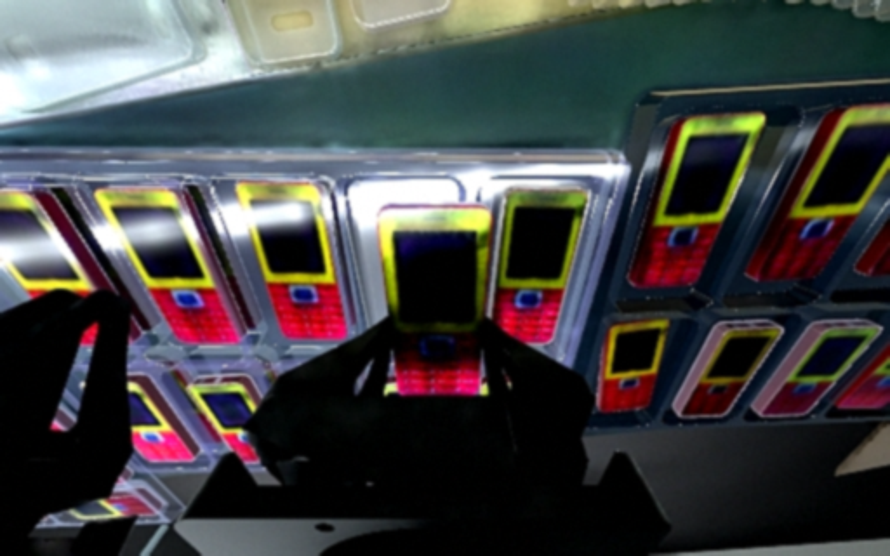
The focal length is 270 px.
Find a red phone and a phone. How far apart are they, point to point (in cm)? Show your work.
Red phone: pixel (541, 258), depth ≈ 18.6 cm
Phone: pixel (842, 148), depth ≈ 17.4 cm
Offset in the image plane ≈ 20.3 cm
Depth offset = 18.6 - 17.4 = 1.2 cm
Total distance = sqrt(offset in the image plane^2 + depth offset^2) = sqrt(20.3^2 + 1.2^2) = 20.3 cm
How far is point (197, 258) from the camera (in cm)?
18.5
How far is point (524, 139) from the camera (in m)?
0.182
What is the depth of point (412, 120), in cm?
17.7
